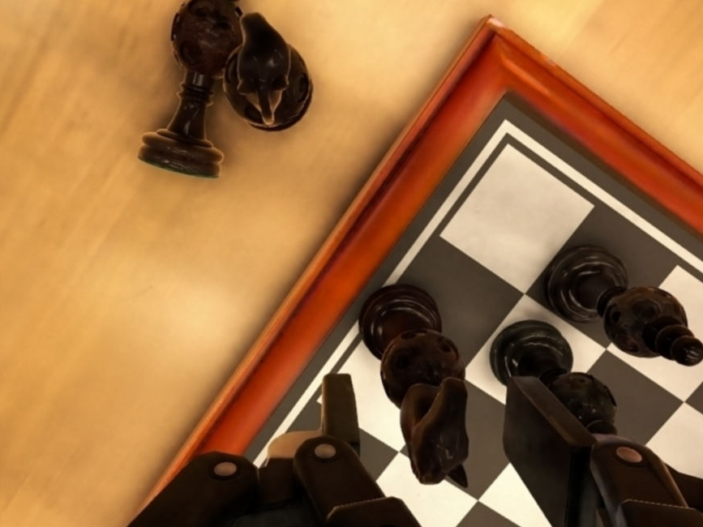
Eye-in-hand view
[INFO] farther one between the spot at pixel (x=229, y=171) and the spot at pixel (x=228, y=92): The spot at pixel (x=229, y=171)
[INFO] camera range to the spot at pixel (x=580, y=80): 23.8cm
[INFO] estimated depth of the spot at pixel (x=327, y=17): 22.4cm
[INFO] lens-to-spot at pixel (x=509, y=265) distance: 23.2cm
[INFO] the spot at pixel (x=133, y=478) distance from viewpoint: 26.3cm
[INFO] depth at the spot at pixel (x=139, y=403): 25.5cm
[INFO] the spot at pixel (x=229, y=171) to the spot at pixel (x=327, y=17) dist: 6.7cm
